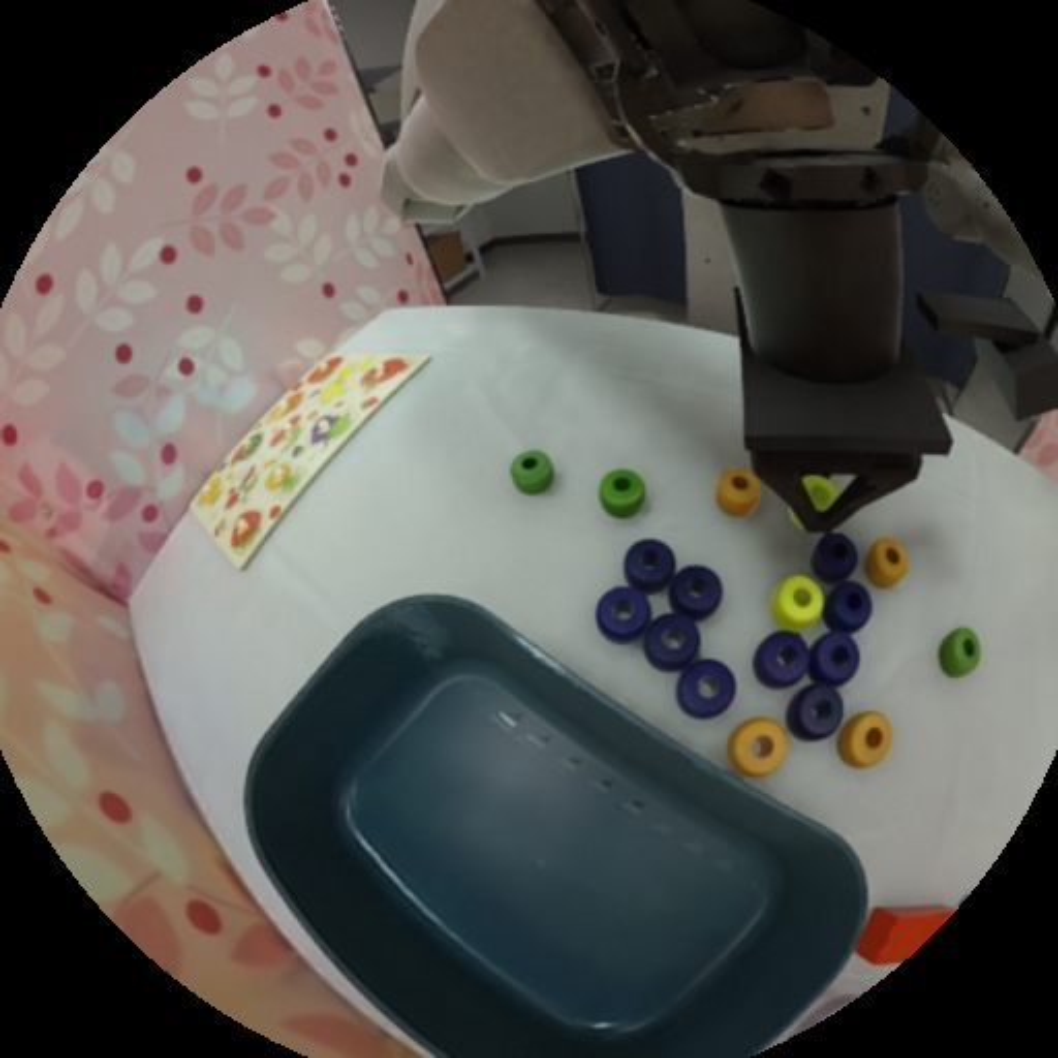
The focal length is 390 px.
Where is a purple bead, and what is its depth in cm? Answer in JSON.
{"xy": [629, 633], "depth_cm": 17.7}
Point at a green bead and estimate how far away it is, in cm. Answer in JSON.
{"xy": [959, 647], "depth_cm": 11.4}
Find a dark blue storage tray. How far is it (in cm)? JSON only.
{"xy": [689, 906], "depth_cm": 10.7}
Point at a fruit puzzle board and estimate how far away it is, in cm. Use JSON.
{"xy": [215, 523], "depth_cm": 33.7}
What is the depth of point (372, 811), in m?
0.161
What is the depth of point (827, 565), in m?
0.167
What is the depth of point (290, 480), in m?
0.335
